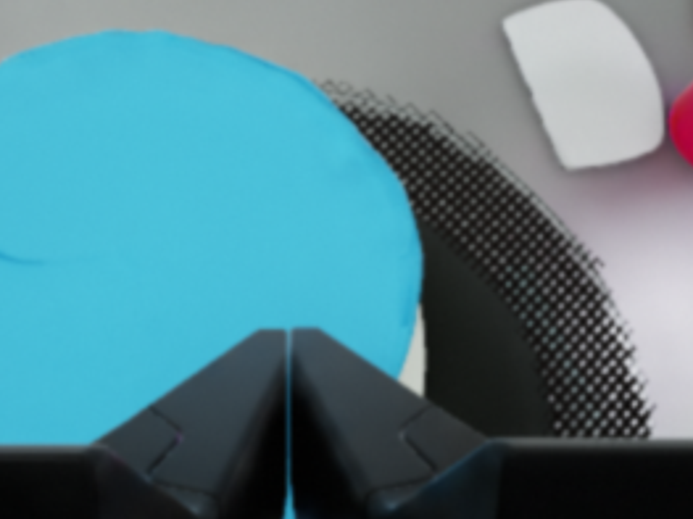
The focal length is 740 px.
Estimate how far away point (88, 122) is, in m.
0.190
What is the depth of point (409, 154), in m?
0.313
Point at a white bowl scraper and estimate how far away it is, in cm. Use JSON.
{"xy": [565, 77], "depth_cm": 44.6}
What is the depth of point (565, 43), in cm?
45.3
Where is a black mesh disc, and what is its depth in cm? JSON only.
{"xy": [475, 306], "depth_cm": 29.7}
